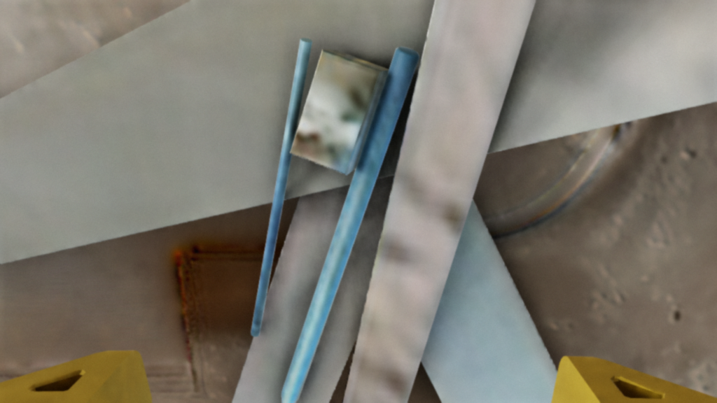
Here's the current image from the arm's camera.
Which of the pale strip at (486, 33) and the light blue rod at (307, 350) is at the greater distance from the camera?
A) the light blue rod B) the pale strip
A
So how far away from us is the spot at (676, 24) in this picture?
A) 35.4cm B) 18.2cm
B
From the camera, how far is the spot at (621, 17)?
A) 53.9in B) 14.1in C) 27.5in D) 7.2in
D
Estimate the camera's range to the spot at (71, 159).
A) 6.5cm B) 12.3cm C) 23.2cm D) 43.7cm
C
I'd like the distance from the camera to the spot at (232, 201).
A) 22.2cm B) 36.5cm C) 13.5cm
A
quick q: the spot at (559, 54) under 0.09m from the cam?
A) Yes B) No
B
